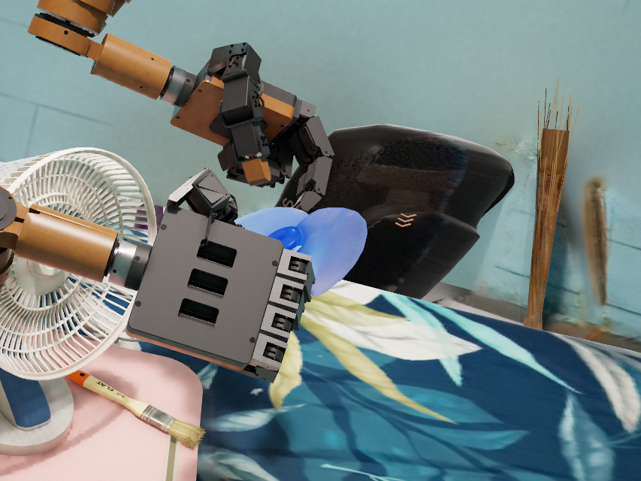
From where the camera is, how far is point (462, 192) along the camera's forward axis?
2.323 m

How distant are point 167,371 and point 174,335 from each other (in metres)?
0.623

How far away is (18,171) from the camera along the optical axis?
125.9 centimetres

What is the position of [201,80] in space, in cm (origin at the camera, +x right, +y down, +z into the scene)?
(-14.1, -18.9, 135.1)

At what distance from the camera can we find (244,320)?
1060mm

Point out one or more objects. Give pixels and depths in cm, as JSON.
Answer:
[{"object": "paint brush", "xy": [191, 432], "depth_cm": 153.9}, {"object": "twig broom", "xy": [546, 176], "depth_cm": 241.1}]

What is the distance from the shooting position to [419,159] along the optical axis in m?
2.211

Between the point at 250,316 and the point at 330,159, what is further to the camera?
the point at 330,159

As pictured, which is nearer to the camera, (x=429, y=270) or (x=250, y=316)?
(x=250, y=316)

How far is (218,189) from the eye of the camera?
42.52 inches

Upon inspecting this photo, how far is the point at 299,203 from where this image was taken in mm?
1352

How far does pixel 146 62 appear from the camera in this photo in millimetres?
1352

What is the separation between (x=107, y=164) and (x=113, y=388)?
0.366 m

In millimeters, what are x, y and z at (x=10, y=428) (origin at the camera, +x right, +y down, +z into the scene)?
(-387, 235, 1429)

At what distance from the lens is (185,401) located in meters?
1.611

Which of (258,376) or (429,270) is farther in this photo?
(429,270)

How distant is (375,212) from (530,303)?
435mm

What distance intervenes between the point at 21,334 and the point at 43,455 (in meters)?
0.182
